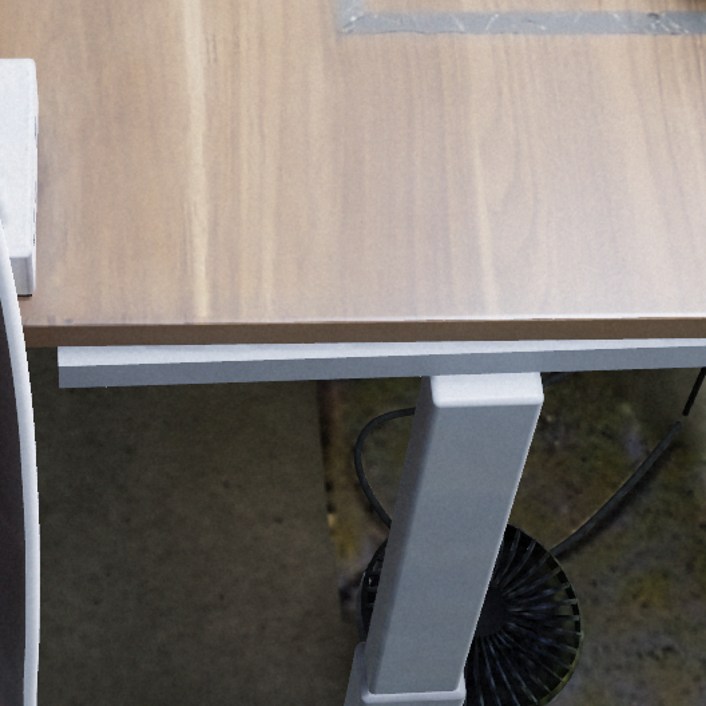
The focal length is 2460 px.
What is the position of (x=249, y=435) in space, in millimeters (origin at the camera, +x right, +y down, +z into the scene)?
(-100, 80, 2382)

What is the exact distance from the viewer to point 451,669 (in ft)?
5.91

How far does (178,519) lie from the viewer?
2328 millimetres

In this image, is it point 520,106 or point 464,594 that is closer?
point 520,106

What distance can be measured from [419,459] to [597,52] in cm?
27.9

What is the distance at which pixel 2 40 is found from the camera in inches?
59.69

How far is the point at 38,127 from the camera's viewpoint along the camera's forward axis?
58.43 inches

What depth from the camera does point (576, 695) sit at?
2268 mm

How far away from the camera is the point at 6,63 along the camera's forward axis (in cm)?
144.9

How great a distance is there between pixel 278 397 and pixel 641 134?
3.080 feet

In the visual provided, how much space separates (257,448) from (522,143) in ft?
3.00

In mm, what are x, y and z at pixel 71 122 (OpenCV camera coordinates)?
(-171, -140, 1488)

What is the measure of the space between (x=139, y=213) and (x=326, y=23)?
7.37 inches

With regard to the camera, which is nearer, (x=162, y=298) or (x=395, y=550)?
(x=162, y=298)

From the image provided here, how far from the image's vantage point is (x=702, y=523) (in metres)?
2.37

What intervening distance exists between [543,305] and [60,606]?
3.098 feet

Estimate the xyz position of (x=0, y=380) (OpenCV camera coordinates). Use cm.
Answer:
(-15.6, 1.2, 108.4)

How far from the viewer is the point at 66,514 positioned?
2.32m

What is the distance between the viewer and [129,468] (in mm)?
2352

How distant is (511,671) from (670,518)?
280 millimetres

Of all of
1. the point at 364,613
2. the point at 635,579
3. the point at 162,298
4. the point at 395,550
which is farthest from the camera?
the point at 635,579

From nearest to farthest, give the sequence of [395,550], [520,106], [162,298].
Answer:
[162,298], [520,106], [395,550]
